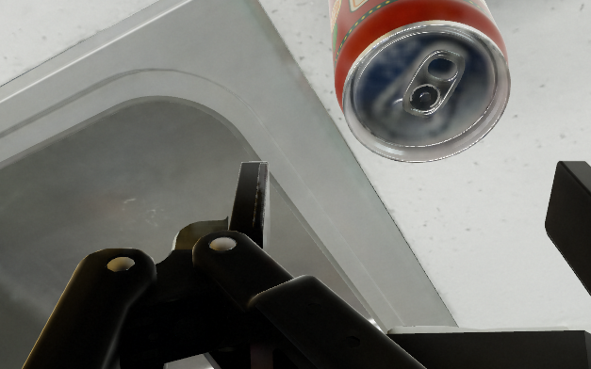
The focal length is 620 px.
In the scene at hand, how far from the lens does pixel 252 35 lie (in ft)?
0.971

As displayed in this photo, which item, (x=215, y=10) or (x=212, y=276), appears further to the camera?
(x=215, y=10)

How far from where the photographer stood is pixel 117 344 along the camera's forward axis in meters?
0.098

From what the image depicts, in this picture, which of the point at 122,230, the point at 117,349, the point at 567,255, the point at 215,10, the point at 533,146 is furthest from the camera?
the point at 122,230

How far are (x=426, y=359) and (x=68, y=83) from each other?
0.270 metres

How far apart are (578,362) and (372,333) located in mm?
32

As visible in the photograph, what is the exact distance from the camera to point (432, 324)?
1.475ft

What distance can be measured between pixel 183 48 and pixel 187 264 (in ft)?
0.655

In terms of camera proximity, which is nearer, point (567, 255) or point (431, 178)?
point (567, 255)

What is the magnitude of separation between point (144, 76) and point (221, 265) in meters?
0.231

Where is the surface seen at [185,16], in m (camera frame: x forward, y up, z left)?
(0.290, 0.079, 0.051)

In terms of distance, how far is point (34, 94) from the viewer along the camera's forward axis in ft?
1.048

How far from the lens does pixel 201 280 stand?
116 millimetres

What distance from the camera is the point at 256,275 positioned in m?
0.109

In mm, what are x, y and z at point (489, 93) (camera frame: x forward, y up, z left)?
(203, 30, -63)

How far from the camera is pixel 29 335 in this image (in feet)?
1.991

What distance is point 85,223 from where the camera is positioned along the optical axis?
0.572m
